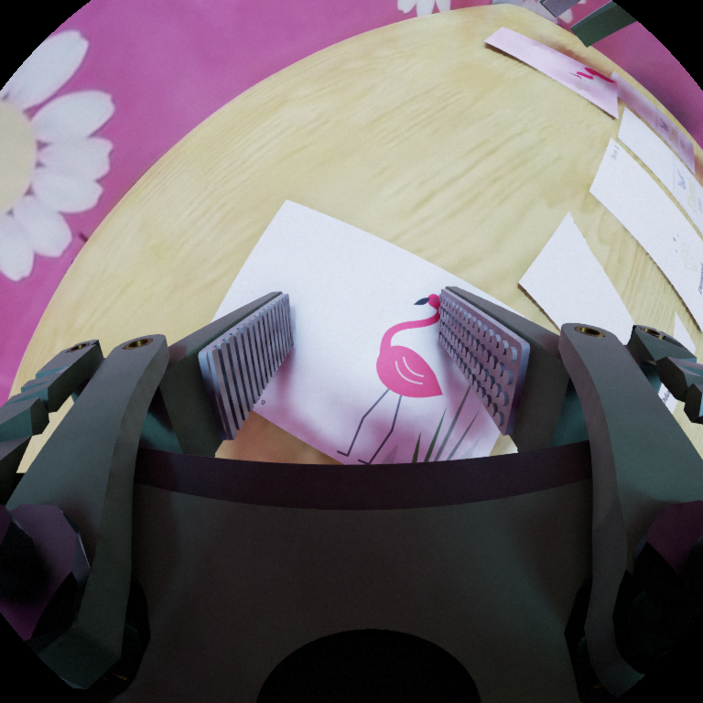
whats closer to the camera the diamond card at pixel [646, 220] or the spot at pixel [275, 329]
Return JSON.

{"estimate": "spot at pixel [275, 329]"}

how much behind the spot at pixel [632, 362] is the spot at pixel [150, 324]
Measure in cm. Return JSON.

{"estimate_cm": 10.7}

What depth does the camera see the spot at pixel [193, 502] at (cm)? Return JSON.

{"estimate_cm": 1.9}

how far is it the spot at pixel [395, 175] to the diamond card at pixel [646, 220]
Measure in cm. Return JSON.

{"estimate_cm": 18.5}

